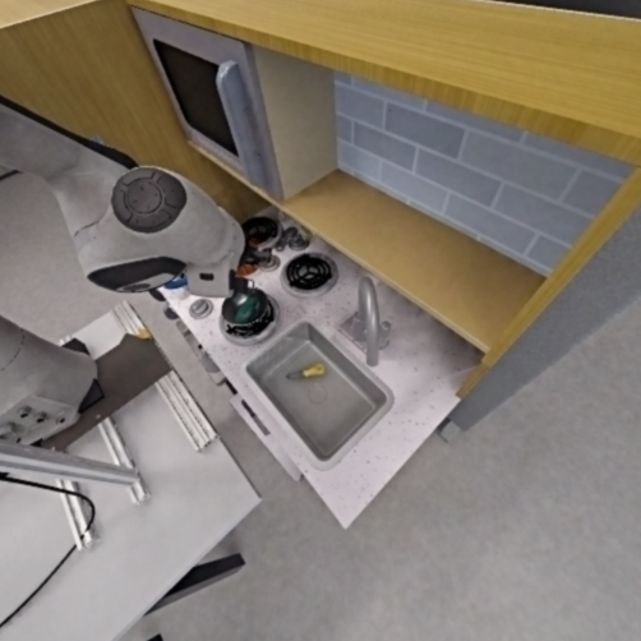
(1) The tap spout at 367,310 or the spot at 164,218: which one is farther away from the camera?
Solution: tap spout at 367,310
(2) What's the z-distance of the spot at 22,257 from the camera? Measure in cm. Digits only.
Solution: 179.6
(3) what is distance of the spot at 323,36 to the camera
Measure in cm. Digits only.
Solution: 26.6
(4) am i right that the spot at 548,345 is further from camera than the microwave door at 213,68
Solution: Yes
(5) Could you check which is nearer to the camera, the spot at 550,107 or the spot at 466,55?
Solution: spot at 550,107
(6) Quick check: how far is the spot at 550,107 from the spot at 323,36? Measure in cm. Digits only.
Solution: 20.3
